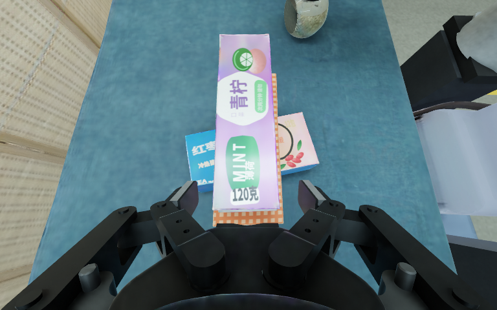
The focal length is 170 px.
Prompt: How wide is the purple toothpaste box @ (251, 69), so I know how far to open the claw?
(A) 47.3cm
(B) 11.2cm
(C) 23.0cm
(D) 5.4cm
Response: D

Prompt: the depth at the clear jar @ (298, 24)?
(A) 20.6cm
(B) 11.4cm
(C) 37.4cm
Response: C

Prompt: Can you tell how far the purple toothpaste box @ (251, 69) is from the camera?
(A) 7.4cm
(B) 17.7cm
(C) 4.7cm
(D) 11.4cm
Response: B

